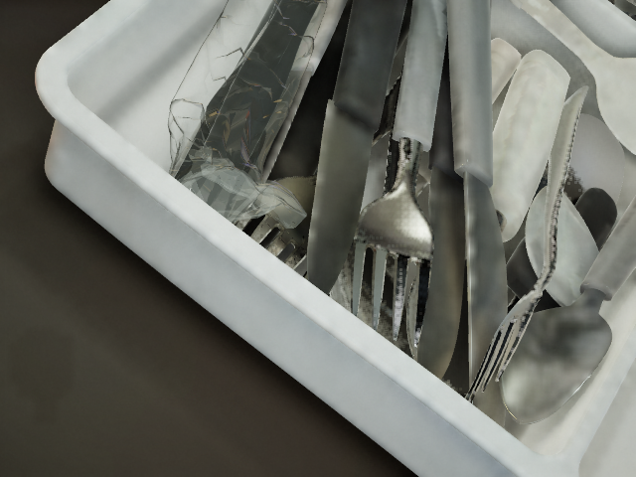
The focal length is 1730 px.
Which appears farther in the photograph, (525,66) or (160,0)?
(525,66)

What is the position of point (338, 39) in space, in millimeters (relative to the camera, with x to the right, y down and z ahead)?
(7, -68, 593)

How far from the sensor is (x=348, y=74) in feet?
1.87

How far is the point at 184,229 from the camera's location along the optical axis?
1.656 feet

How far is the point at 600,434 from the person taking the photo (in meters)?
0.57

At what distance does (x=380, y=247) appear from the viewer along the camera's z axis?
1.773 feet

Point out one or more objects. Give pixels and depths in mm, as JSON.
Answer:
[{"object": "fork", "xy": [388, 229], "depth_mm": 547}, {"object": "knife", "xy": [461, 32], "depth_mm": 603}, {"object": "wrapped cutlery", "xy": [226, 74], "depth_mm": 539}]

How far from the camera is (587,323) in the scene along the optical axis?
0.56 metres

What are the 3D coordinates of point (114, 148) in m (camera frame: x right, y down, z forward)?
(-0.057, -0.025, 0.489)

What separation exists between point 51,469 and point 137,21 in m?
0.14

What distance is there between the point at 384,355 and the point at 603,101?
0.630 ft

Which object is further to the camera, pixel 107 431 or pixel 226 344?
pixel 226 344

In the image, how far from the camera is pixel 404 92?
0.58 meters

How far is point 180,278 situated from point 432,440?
89 millimetres

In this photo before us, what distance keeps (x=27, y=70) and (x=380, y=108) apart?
115 millimetres

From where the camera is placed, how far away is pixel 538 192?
61.8cm

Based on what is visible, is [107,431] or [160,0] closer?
[107,431]

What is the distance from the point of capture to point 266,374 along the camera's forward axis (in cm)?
52.7
